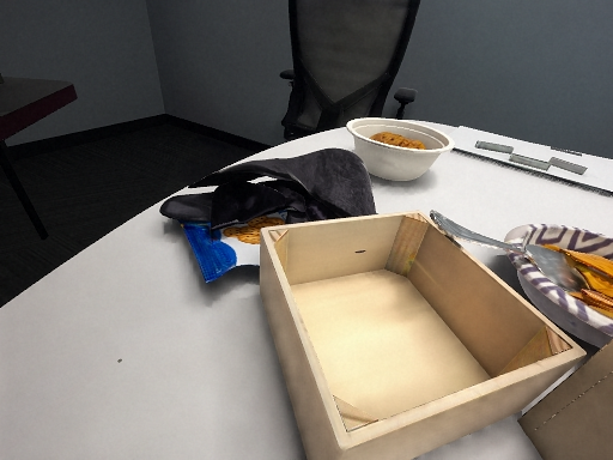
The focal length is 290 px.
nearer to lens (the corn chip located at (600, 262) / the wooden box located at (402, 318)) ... the wooden box
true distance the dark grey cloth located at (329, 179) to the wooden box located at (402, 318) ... 141 mm
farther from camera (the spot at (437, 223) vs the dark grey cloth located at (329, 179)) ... the dark grey cloth located at (329, 179)
